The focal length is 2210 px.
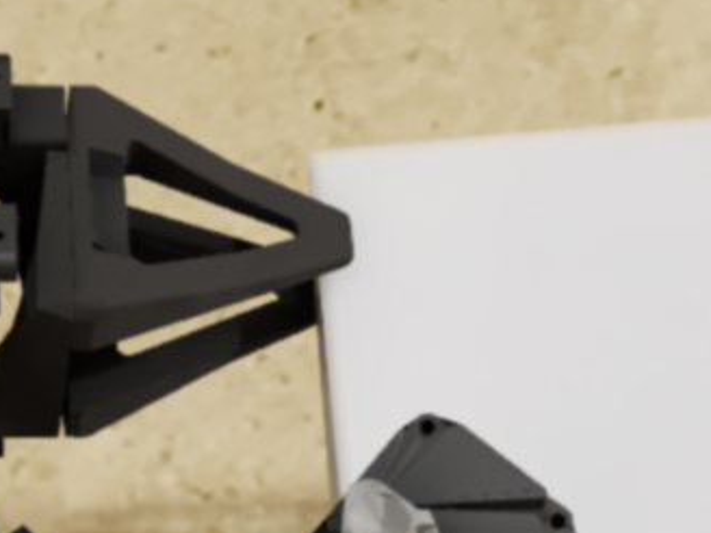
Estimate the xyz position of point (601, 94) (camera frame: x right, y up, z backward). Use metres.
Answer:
(0.096, 0.067, -0.875)

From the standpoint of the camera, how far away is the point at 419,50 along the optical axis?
2.910 ft

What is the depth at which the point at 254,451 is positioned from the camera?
80.1cm

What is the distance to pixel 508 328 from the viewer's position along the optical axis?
1.837ft

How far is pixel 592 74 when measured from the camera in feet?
2.886

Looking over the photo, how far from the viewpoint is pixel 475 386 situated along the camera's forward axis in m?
0.552

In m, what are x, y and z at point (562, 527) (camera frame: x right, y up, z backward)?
(0.026, -0.033, -0.281)

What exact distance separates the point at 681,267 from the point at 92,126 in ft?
0.505

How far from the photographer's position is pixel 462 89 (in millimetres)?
877

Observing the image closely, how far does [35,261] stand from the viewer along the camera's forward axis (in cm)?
53.0

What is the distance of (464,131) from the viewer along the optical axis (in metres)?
0.868

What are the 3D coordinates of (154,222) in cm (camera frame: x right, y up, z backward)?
(-5.4, 1.2, -59.9)

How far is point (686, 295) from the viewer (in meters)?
0.563

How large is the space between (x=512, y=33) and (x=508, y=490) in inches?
24.70
